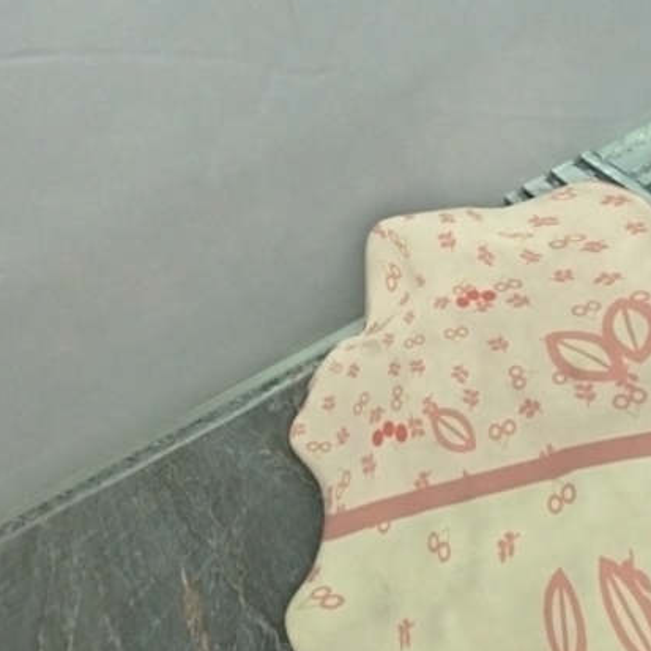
Input: What distance is there between the cream cloth near (590, 464) and pixel (383, 476)?
A: 11.3 centimetres
B: 5.2 centimetres
C: 24.6 centimetres
Output: A
Input: Which has the larger distance to the camera, pixel (626, 486) or pixel (380, 483)?
A: pixel (626, 486)
B: pixel (380, 483)
Output: B
Input: Between pixel (383, 476) and the cream cloth near (590, 464), what's closest to the camera?
A: pixel (383, 476)
B: the cream cloth near (590, 464)
Output: B
